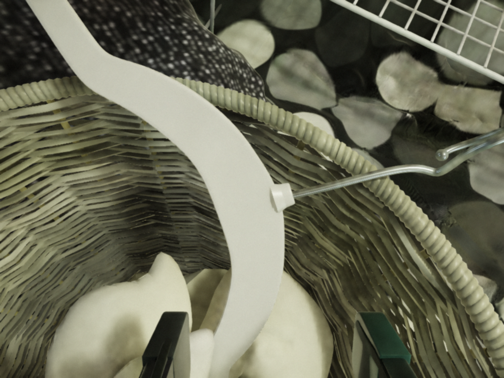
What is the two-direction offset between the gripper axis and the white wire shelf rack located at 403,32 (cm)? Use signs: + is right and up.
[13.7, 12.0]
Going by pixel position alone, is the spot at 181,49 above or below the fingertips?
above
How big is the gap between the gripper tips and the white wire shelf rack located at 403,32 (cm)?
33.5
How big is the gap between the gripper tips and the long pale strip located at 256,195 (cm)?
4.8
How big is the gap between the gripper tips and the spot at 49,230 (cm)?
16.8
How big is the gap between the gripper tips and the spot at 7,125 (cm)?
13.7
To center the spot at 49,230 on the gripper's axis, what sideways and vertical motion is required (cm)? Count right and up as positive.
[-12.6, -1.1]
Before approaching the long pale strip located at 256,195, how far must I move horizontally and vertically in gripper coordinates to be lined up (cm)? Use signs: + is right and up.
[-0.4, 3.3]
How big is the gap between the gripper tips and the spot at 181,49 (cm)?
31.9
